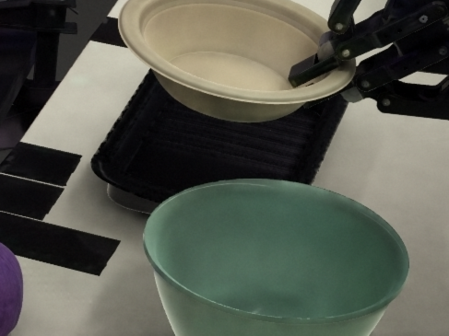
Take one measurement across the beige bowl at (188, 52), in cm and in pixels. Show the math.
Actual size ≈ 15.4 cm
Edge pixels: (118, 27), (351, 79)
Size in pixels = sqrt((351 - 118)^2 + (79 - 27)^2) = 239 px
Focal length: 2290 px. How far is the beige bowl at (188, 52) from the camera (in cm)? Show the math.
Depth = focal length * actual size / size in pixels = 2290 * 15.4 / 239 = 147.6 cm
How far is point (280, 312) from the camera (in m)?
1.50
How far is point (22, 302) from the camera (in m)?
1.50
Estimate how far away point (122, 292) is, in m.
1.52
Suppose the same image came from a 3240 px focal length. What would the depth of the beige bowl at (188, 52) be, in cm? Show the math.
Depth = focal length * actual size / size in pixels = 3240 * 15.4 / 239 = 208.8 cm
